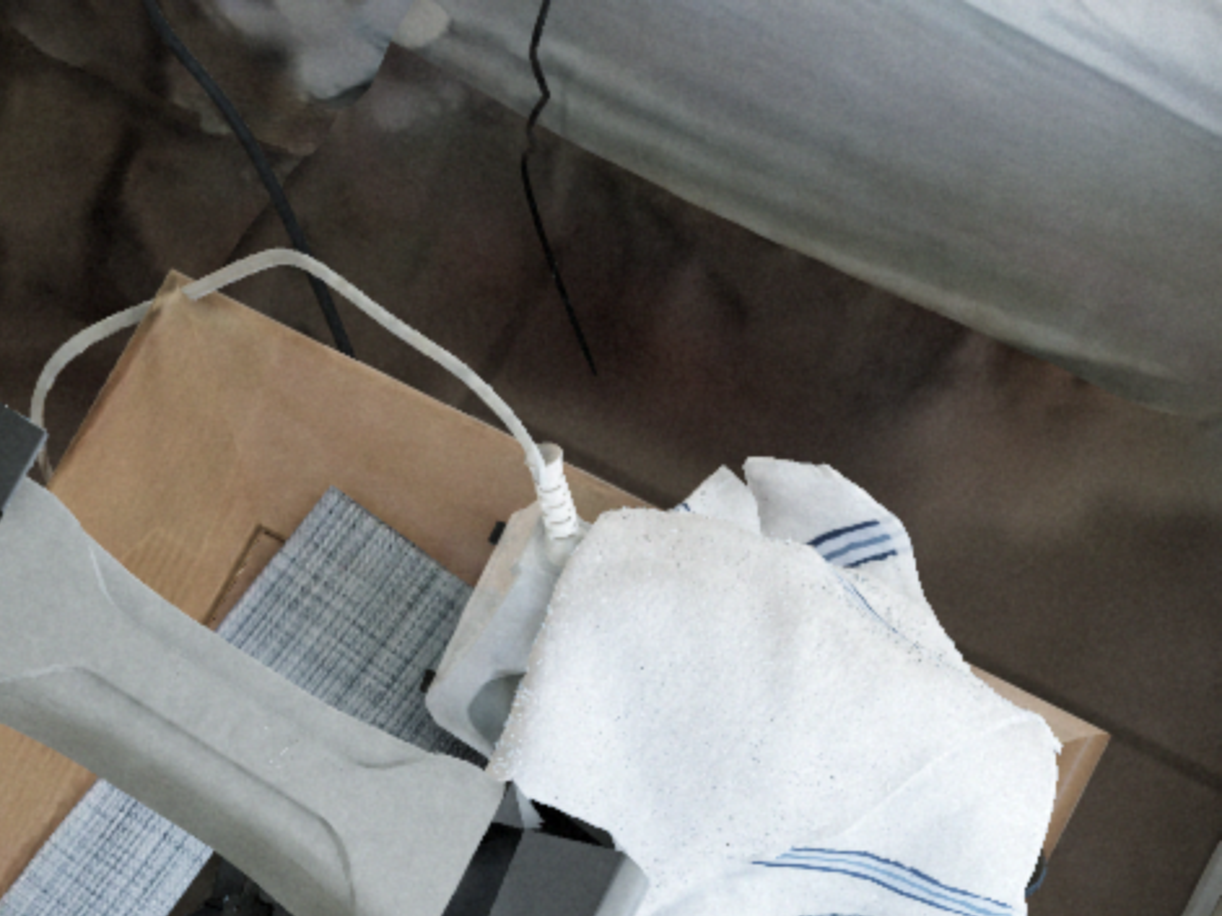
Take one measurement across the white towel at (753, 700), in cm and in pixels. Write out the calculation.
Actual size ≈ 19.8 cm
Endpoints: (532, 652), (1055, 767)
Apparent size = √((1055 - 532)² + (767 - 652)²) = 535 px
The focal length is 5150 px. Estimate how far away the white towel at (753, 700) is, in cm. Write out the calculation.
Distance = focal length × actual size / apparent size = 5150 × 19.8 / 535 = 190.6 cm
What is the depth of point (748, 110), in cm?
244.4
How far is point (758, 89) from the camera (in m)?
2.418
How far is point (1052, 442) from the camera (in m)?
2.731
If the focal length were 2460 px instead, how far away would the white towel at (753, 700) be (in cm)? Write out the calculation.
Distance = focal length × actual size / apparent size = 2460 × 19.8 / 535 = 91.0 cm
